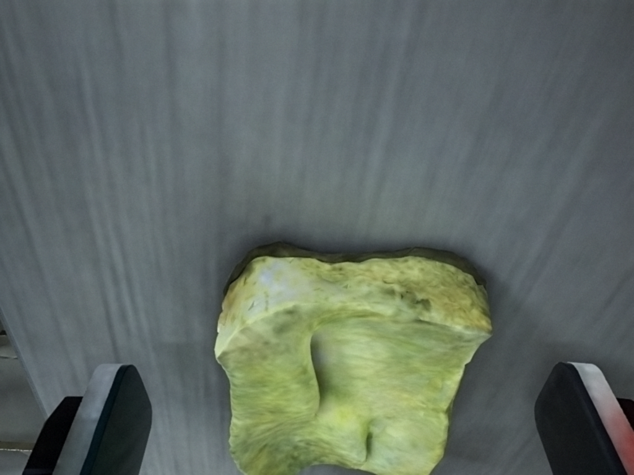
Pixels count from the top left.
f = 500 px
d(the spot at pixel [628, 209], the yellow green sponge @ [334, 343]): 62 millimeters.
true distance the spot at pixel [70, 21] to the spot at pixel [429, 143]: 59 millimeters.
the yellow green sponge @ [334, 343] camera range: 100 millimeters.
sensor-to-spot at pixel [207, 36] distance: 74 millimeters.
